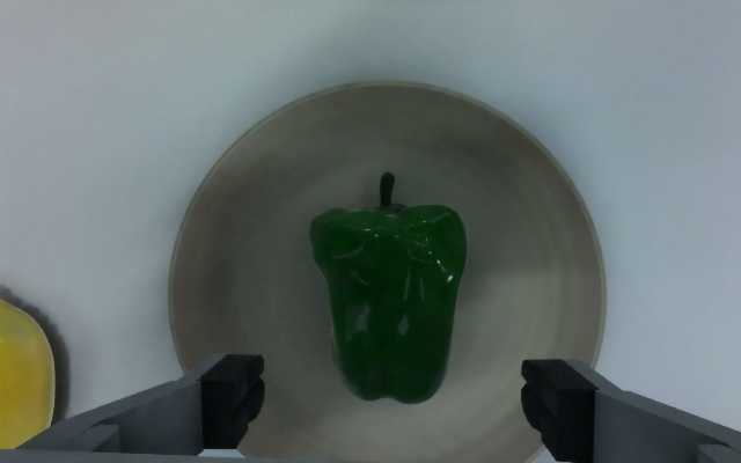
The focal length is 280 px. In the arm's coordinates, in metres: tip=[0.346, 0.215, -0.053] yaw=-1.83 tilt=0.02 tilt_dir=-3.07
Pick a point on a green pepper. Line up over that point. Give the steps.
Green pepper: pixel (381, 336)
Where the gripper would land: (388, 336)
Offset right in the image ≈ -0.003 m
Offset up in the image ≈ 0.000 m
Image right, in the arm's axes = (cos(yaw), sin(yaw)) = (cos(-1.83), sin(-1.83)) = (-0.256, -0.967)
Image up, in the arm's axes = (-sin(yaw), cos(yaw)) = (0.967, -0.256)
Move = offset right × image right + offset up × image up = -0.003 × (-0.256, -0.967) + 0.000 × (0.967, -0.256) = (0.001, 0.003) m
Target = tip + move = (0.346, 0.215) + (0.001, 0.003) = (0.347, 0.218) m
Length of the move = √(0.001² + 0.003²) = 0.003 m
Lined up to begin with (within 0.02 m)? 0.003 < 0.02, so yes
